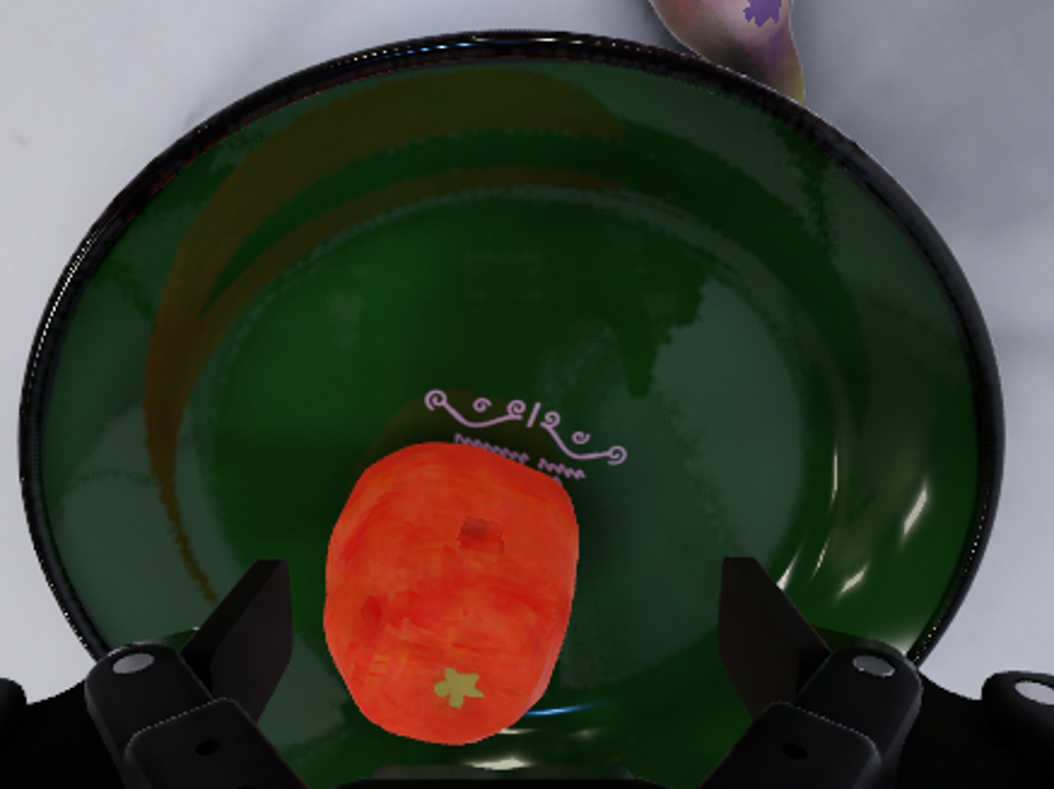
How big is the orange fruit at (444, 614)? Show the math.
Physical span ≈ 6.9 cm
Edge pixels: (429, 740), (466, 444)
Span in the image = √((466 − 429)² + (740 − 444)²) = 298 px
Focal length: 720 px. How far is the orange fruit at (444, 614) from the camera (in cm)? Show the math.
Distance = focal length × physical span / span in the image = 720 × 6.9 / 298 = 16.7 cm
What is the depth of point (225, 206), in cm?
14.1
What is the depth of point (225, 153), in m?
0.131
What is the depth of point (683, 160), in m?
0.141
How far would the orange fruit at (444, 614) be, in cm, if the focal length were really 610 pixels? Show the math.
Distance = focal length × physical span / span in the image = 610 × 6.9 / 298 = 14.1 cm
